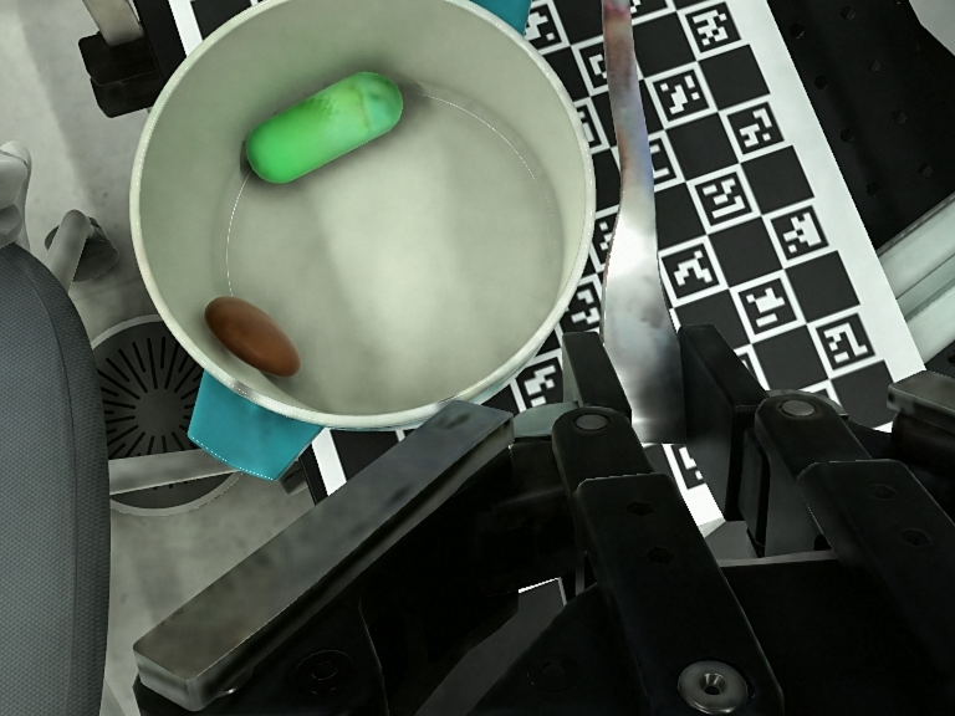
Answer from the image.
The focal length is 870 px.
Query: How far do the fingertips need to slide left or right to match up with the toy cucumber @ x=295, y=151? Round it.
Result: 0.09 meters left
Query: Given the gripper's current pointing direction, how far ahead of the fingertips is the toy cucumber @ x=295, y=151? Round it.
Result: 0.13 meters
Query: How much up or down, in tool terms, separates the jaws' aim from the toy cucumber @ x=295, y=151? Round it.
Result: 0.02 meters up
